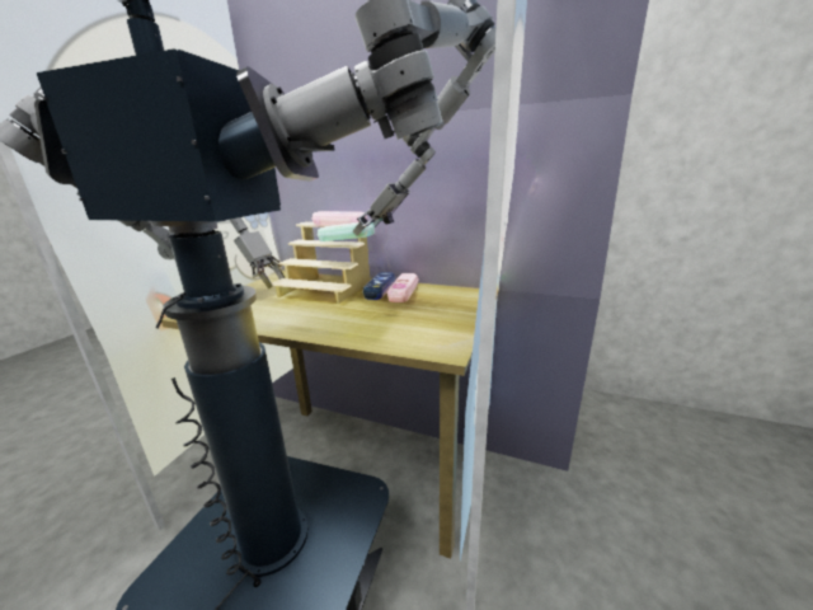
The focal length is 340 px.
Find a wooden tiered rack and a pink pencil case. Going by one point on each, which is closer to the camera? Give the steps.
Wooden tiered rack: at (305, 275), depth ≈ 137.1 cm
Pink pencil case: at (408, 282), depth ≈ 121.6 cm
Comparison: 121.6 < 137.1
Answer: pink pencil case
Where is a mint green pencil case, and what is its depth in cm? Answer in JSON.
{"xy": [341, 230], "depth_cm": 113.6}
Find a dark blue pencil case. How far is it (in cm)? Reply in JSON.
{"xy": [379, 284], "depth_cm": 121.3}
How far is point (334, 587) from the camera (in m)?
0.815
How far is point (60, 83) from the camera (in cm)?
50.3
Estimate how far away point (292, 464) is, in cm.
116.6
